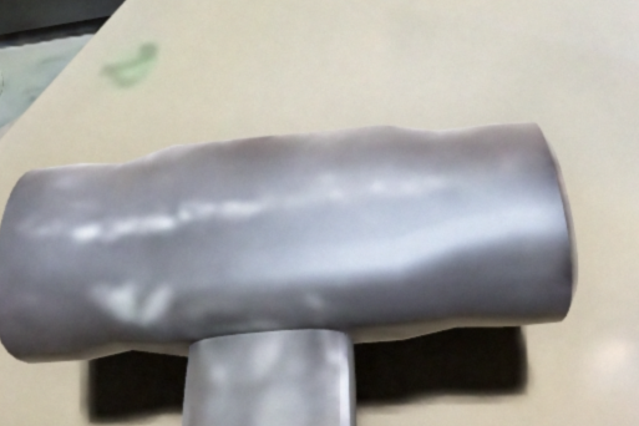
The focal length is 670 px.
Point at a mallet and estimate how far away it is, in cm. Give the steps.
Location: (274, 310)
Endpoints: (33, 363), (567, 312)
Size in pixels = √((567 - 33)² + (363 - 312)²) = 536 px
Physical size ≈ 8.8 cm
Distance from the camera = focal length × physical size / size in pixels = 670 × 8.8 / 536 = 11.0 cm
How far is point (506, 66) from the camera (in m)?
0.175
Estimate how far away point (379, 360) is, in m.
0.146
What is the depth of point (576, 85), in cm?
17.1
